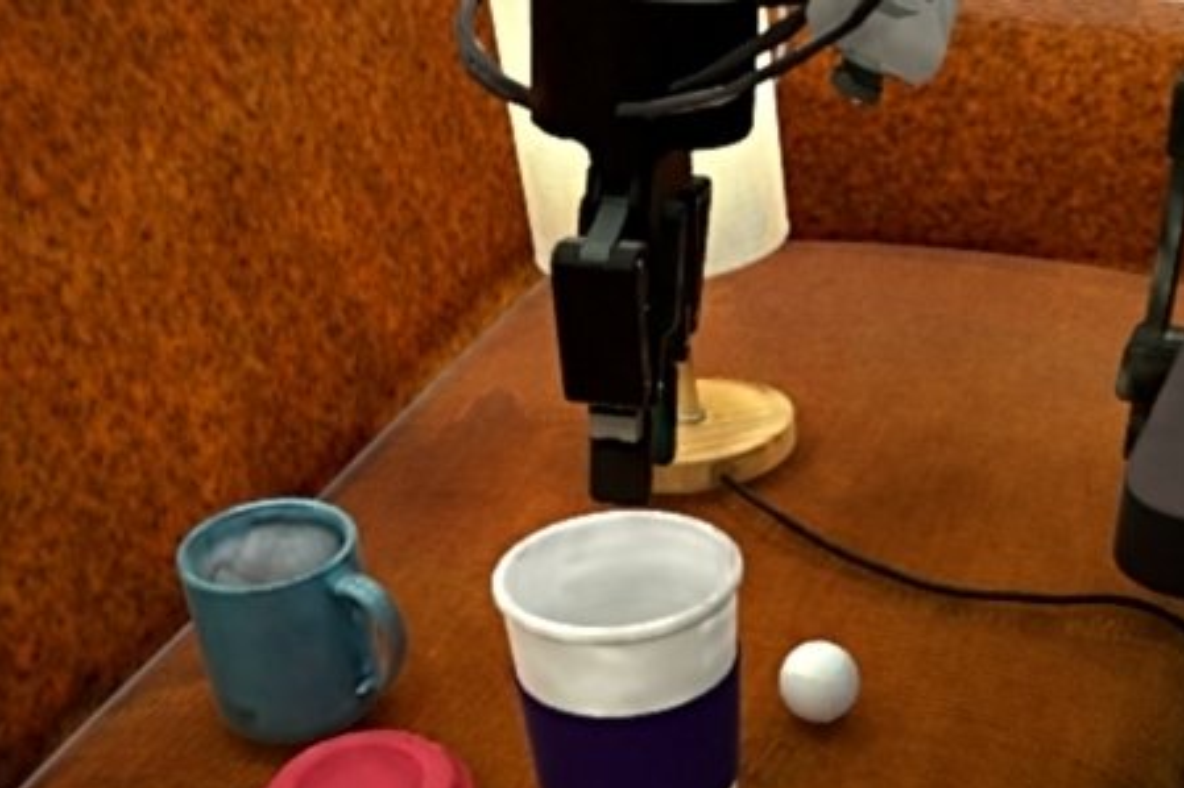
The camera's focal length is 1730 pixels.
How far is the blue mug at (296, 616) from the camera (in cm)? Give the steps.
Actual span ≈ 11.4 cm
Edges: (266, 501), (328, 734)
Span in the image = √((328 − 266)² + (734 − 501)²) = 241 px
Distance from the camera = focal length × actual span / span in the image = 1730 × 11.4 / 241 = 81.8 cm
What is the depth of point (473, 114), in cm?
128.7
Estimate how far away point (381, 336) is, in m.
1.16
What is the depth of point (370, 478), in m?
1.07
